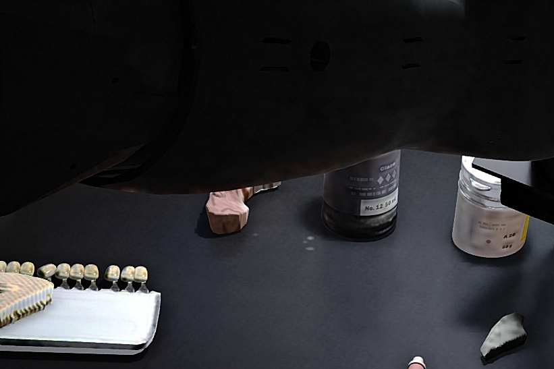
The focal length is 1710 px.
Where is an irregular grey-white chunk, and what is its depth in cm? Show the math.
Pixel: (505, 335)
Edges: (497, 322), (509, 350)
Size in the image = √((509 - 497)² + (350 - 322)²) = 30 px
Actual size ≈ 1.6 cm
Depth = focal length · actual size / size in the image = 1710 · 1.6 / 30 = 91.2 cm
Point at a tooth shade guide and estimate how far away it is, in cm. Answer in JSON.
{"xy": [75, 307], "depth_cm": 92.5}
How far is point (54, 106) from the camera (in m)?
0.481
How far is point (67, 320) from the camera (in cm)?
91.4
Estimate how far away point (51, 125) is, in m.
0.486
